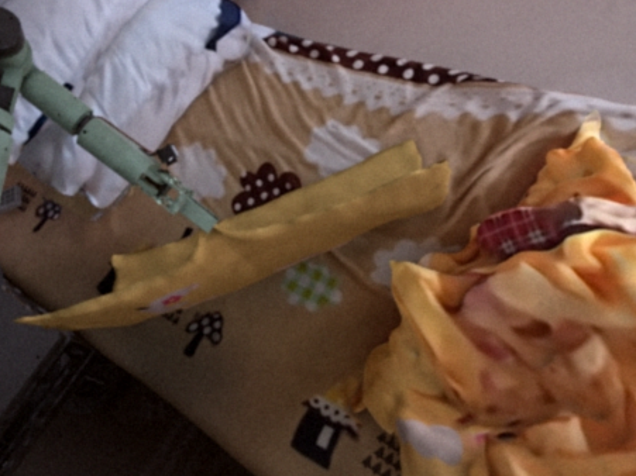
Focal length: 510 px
Question: Tell me if the surface at (x=543, y=193) is beyond 20 inches from the camera.
Answer: yes

Question: Find the depth of the surface at (x=532, y=249).
Answer: 30 inches

Question: Who's closer to the camera, the crumpled orange cloth at (x=588, y=152) or the surface at (x=89, y=42)?
Answer: the crumpled orange cloth at (x=588, y=152)

Question: Compute the depth of the crumpled yellow cloth at (x=460, y=361) in camera coordinates.
Answer: 30 inches

Question: How far does the camera sit from the surface at (x=296, y=155)?
Answer: 46 inches

Question: Which is farther from the spot the photo was taken from, the surface at (x=525, y=111) or the surface at (x=508, y=366)?
Answer: the surface at (x=525, y=111)

